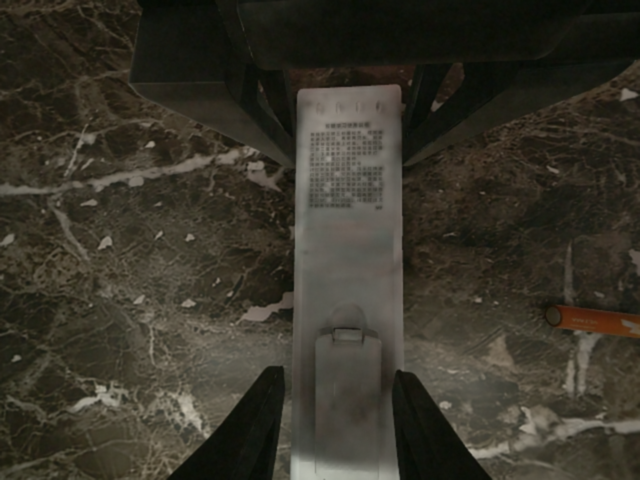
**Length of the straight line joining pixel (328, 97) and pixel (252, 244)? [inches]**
about 3.0 in

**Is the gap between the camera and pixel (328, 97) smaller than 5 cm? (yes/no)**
no

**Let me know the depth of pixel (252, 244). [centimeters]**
about 13.1 cm

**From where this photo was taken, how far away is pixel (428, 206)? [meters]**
about 0.127 m

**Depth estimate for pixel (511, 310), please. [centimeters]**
about 12.4 cm

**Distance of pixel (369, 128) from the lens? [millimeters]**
about 111 mm

